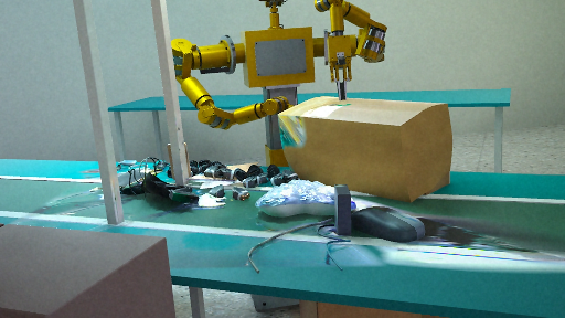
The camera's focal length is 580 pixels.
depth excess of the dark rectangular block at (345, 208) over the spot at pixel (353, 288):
0.31 m
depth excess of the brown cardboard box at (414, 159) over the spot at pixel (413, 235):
0.31 m
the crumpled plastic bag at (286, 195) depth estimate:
1.84 m
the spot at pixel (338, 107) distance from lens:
2.08 m
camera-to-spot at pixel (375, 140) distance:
1.87 m
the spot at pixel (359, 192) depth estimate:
2.03 m
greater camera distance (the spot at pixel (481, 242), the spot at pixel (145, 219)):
the spot at pixel (145, 219)
